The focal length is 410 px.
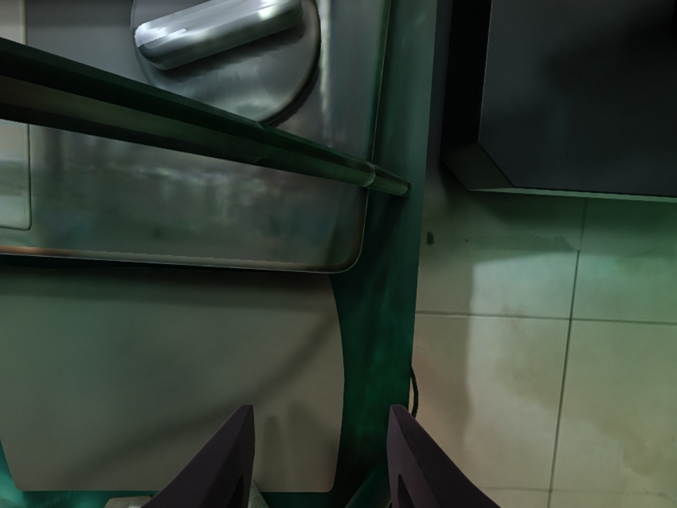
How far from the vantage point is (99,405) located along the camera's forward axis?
0.414ft

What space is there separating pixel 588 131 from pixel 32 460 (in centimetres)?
70.4

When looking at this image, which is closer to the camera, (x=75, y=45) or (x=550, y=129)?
(x=75, y=45)

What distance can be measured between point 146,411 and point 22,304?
0.156ft

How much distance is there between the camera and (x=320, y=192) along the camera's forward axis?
90mm

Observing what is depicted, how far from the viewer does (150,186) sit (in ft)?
0.293

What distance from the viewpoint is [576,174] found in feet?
2.001

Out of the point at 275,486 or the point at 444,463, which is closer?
the point at 444,463

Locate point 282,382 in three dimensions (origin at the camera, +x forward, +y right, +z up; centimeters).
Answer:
(12.6, -1.7, -3.9)

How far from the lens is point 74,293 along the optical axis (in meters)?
0.121

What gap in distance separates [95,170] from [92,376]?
69mm

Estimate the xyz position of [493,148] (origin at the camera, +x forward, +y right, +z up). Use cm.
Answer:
(60.2, 22.7, 15.5)

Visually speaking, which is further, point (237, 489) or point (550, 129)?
point (550, 129)

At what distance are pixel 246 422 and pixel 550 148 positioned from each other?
2.102ft

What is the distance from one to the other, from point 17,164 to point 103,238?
2.3 centimetres

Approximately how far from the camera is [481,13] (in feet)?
1.997

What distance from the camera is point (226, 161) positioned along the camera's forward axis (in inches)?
3.51

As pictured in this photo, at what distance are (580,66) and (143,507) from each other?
717mm

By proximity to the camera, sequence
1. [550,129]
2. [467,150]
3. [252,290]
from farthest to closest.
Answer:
[467,150] > [550,129] > [252,290]

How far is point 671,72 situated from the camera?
1.943ft

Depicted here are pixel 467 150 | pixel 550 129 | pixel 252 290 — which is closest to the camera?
pixel 252 290

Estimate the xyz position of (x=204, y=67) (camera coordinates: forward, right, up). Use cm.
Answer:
(8.3, -2.7, 3.8)

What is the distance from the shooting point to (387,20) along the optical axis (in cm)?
8.8
